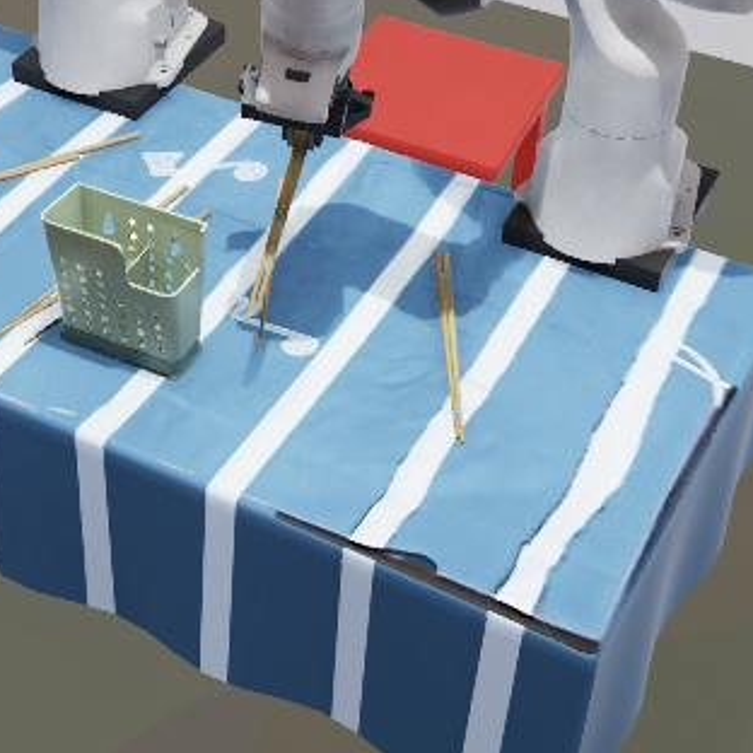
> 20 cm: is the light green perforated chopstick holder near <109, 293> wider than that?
No.
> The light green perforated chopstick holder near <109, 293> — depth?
146 cm.
